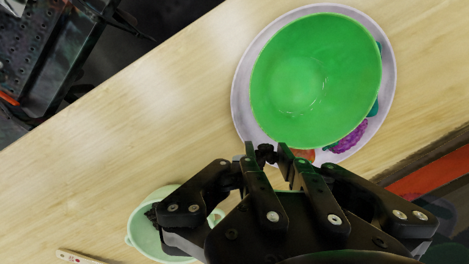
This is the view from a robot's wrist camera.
in-plane offset from the gripper axis to the bright green bowl at (329, 88): Right 11.4 centimeters / up 5.0 centimeters.
side offset from the gripper to the spot at (124, 214): Left 26.0 centimeters.
required gripper move to reach the spot at (77, 54): Left 33.4 centimeters / up 10.5 centimeters / forward 19.5 centimeters.
fingertip offset to the spot at (360, 52): Right 12.2 centimeters / up 9.7 centimeters / forward 6.9 centimeters.
